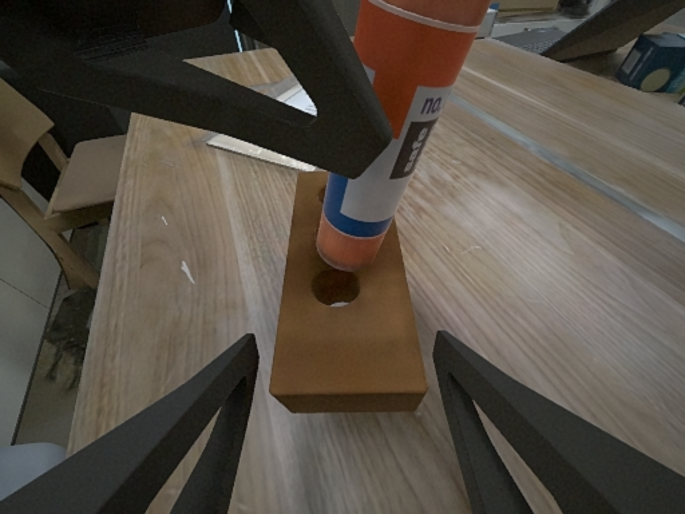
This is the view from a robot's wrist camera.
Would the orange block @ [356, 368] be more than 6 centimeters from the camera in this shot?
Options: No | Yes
Yes
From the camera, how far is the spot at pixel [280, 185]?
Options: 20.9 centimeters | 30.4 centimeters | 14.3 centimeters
30.4 centimeters
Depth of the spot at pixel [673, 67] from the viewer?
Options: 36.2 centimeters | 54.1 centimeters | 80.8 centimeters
54.1 centimeters
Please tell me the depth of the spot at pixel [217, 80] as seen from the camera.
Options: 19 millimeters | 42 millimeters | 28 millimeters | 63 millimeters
63 millimeters
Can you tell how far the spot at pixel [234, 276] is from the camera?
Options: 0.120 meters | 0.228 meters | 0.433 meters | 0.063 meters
0.228 meters
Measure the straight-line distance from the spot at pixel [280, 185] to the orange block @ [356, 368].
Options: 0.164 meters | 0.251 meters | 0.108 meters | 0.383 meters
0.251 meters
